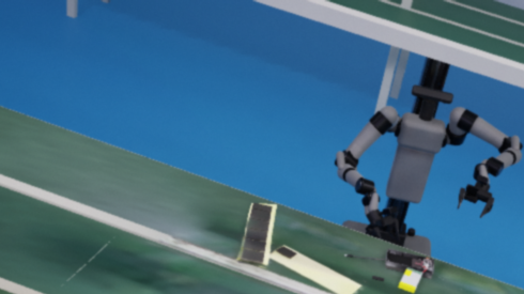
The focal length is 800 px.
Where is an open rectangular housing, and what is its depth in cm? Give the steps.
Location: (403, 260)
Edges: (386, 256), (434, 267)
Apparent span = sqrt((434 - 386)^2 + (267 - 256)^2) = 49 px
Real span: about 17.4 cm
Distance from the camera = focal length * real span / apparent span = 800 * 17.4 / 49 = 284.1 cm
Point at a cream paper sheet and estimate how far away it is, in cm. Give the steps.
Location: (290, 254)
Edges: (274, 250), (353, 291)
Apparent span = sqrt((353 - 274)^2 + (291 - 250)^2) = 89 px
Real span: about 31.1 cm
Distance from the camera = focal length * real span / apparent span = 800 * 31.1 / 89 = 279.6 cm
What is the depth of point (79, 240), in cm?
252.4
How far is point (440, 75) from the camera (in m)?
3.481
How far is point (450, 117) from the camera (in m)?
3.440
